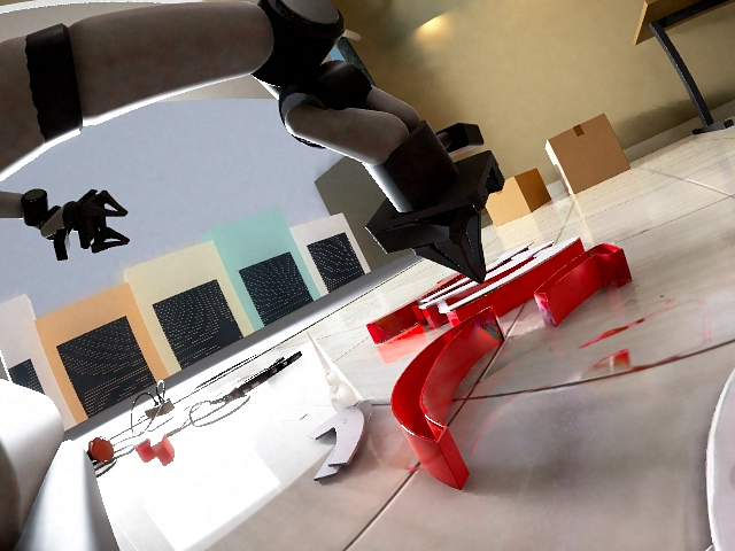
At what distance from the camera does the point at x=634, y=372 appear? Report lengths in millimetres.
around 180 millimeters
Assess if the point at x=590, y=313 is at a larger distance from the camera than the point at x=613, y=218. (yes/no)
no
Checking: how far is the curved red letter shell near x=459, y=346 from my camera right now? Report lengths in millimetres.
around 340 millimeters
Would you say the point at x=137, y=78 is behind the point at x=279, y=57, depth-wise, from the camera's view? (yes/no)
no
